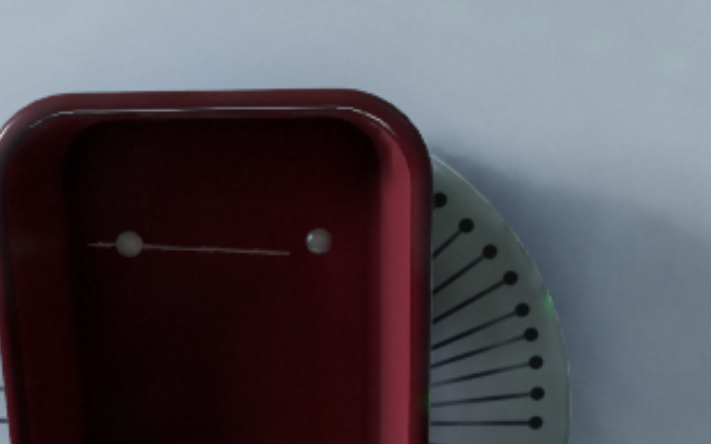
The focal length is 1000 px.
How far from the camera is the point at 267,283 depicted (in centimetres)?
13.1

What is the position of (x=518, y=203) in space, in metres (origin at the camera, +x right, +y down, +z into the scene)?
(0.030, -0.003, 0.188)

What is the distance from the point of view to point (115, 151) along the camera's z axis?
12.7 centimetres

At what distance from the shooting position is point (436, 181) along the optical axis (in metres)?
0.152

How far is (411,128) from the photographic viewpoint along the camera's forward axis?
0.358 feet

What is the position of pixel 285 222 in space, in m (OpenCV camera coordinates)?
(-0.009, 0.000, 0.130)

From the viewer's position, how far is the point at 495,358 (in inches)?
6.24

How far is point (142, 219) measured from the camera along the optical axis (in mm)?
128

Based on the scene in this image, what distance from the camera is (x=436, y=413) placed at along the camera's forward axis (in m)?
0.160

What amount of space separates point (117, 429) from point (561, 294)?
94mm

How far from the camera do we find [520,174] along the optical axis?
0.612 ft
